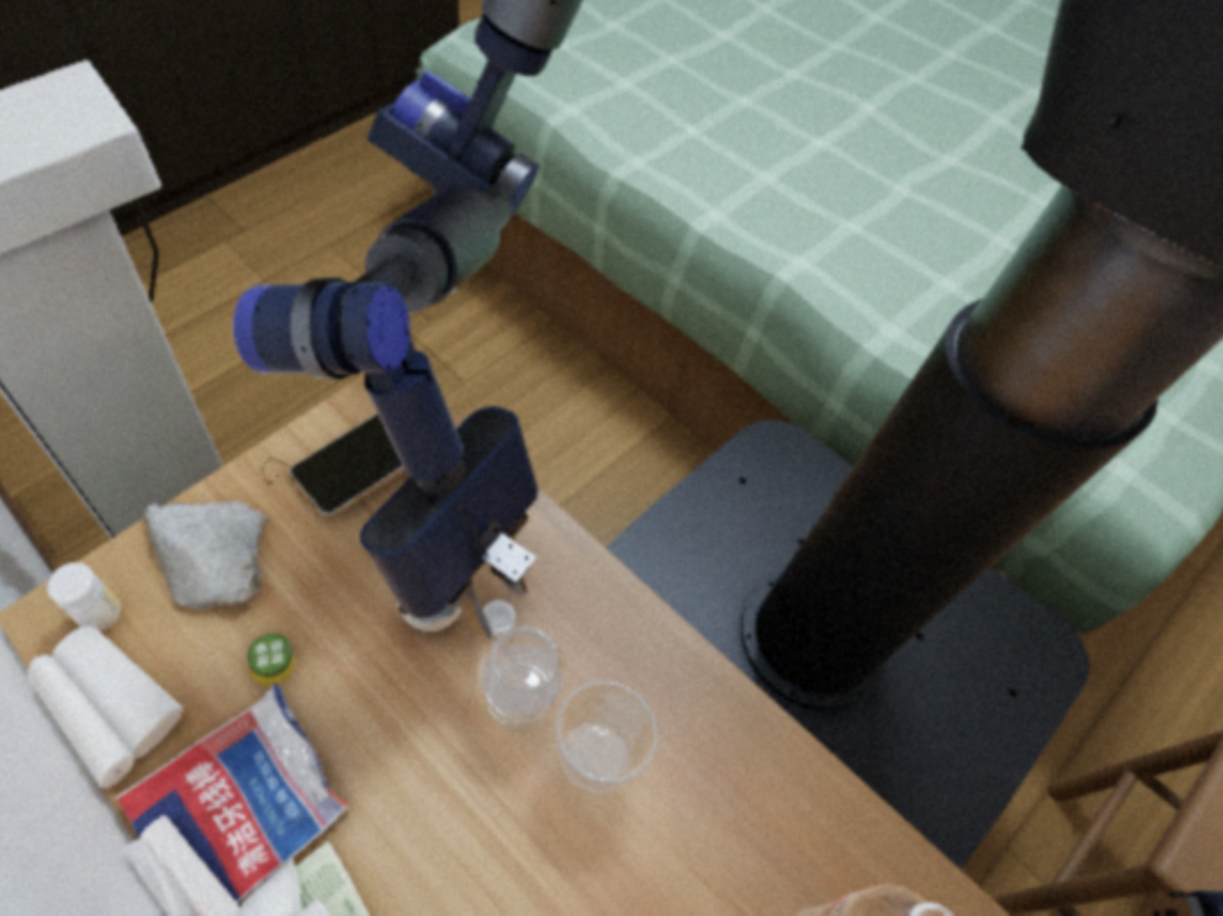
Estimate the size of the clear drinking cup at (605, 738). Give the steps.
Physical size ≈ 8.3 cm
Endpoints: (605, 681), (605, 791)
Apparent size = 791 − 681 = 110 px
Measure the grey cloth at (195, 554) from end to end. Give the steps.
Physical size ≈ 9.7 cm
Endpoints: (156, 556), (256, 553)
Apparent size = √((256 − 156)² + (556 − 553)²) = 100 px
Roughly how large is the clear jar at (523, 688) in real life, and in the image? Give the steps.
Physical size ≈ 9.2 cm
Endpoints: (523, 626), (523, 731)
Apparent size = 731 − 626 = 105 px
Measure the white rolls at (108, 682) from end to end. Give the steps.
Physical size ≈ 12.6 cm
Endpoints: (64, 638), (162, 736)
Apparent size = √((162 − 64)² + (736 − 638)²) = 139 px
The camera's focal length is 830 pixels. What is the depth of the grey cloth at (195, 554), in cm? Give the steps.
Depth = focal length × physical size ÷ apparent size = 830 × 9.7 ÷ 100 = 80.5 cm
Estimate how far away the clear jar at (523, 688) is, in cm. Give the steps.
Depth = focal length × physical size ÷ apparent size = 830 × 9.2 ÷ 105 = 72.7 cm
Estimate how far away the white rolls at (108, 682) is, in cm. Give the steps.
Depth = focal length × physical size ÷ apparent size = 830 × 12.6 ÷ 139 = 75.2 cm
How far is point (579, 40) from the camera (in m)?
1.75
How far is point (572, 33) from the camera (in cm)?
176.6
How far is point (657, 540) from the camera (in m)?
1.22
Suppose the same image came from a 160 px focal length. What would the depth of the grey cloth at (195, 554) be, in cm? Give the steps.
Depth = focal length × physical size ÷ apparent size = 160 × 9.7 ÷ 100 = 15.5 cm
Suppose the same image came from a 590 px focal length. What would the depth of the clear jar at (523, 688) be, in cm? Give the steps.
Depth = focal length × physical size ÷ apparent size = 590 × 9.2 ÷ 105 = 51.7 cm
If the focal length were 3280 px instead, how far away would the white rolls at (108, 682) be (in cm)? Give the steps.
Depth = focal length × physical size ÷ apparent size = 3280 × 12.6 ÷ 139 = 297.3 cm
